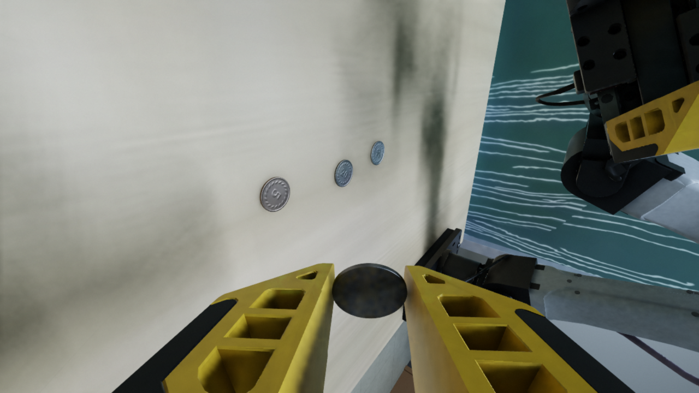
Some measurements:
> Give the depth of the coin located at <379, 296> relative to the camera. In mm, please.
89 mm
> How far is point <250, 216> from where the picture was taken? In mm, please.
178 mm
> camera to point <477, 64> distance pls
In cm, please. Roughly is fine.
46 cm
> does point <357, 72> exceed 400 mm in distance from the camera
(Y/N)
N
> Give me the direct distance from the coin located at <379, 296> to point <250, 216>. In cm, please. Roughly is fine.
12 cm
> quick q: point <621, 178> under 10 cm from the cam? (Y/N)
N
